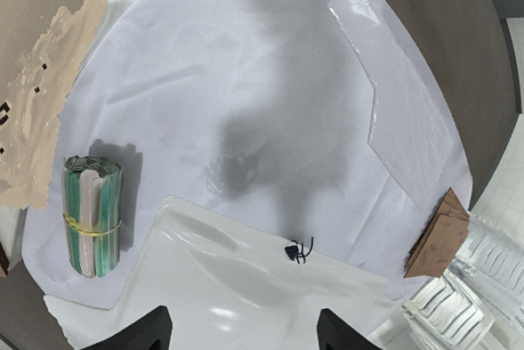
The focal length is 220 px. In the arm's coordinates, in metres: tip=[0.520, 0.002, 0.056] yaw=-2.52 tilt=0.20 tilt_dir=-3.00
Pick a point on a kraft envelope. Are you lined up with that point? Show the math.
Kraft envelope: pixel (450, 238)
Where the gripper would land: (224, 195)
Gap right in the picture ≈ 0.407 m
Gap up in the picture ≈ -0.131 m
Picture right, in the arm's axes = (cos(yaw), sin(yaw)) = (cos(-2.52), sin(-2.52)) = (-0.813, -0.582)
Picture up, in the arm's axes = (-sin(yaw), cos(yaw)) = (0.582, -0.813)
Move = gap right * picture right + gap up * picture up = 0.407 * (-0.813, -0.582) + (-0.131) * (0.582, -0.813) = (-0.407, -0.130) m
Goal = tip + move = (0.520, 0.002) + (-0.407, -0.130) = (0.113, -0.128) m
Length of the move = sqrt((-0.407)^2 + (-0.130)^2) = 0.427 m
Lined up (within 0.02 m)? 0.427 >= 0.02, so no
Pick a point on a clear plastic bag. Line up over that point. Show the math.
Clear plastic bag: pixel (423, 155)
Where the gripper would land: (224, 195)
Gap right in the picture ≈ 0.246 m
Gap up in the picture ≈ 0.031 m
Picture right, in the arm's axes = (cos(yaw), sin(yaw)) = (cos(-2.52), sin(-2.52)) = (-0.813, -0.582)
Picture up, in the arm's axes = (-sin(yaw), cos(yaw)) = (0.582, -0.813)
Move = gap right * picture right + gap up * picture up = 0.246 * (-0.813, -0.582) + 0.031 * (0.582, -0.813) = (-0.182, -0.168) m
Goal = tip + move = (0.520, 0.002) + (-0.182, -0.168) = (0.338, -0.166) m
Length of the move = sqrt((-0.182)^2 + (-0.168)^2) = 0.248 m
Lined up before moving (within 0.02 m)? 0.248 >= 0.02, so no
